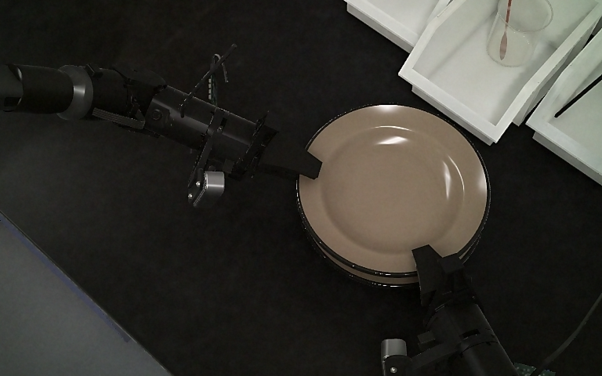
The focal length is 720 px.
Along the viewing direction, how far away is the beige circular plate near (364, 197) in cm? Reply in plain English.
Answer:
Roughly 87.2 cm.
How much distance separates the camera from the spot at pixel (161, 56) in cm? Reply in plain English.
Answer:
It's about 104.2 cm away.
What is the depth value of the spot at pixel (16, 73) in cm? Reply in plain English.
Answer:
The spot at pixel (16, 73) sits about 67.3 cm away.
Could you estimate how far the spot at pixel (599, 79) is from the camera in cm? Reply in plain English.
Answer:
92.4 cm from the camera.
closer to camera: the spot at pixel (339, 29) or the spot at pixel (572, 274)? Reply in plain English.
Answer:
The closer one is the spot at pixel (572, 274).
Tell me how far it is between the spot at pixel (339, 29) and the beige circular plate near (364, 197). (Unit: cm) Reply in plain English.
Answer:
My estimate is 31.5 cm.
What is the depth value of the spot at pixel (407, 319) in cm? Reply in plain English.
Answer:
Estimated at 86.7 cm.
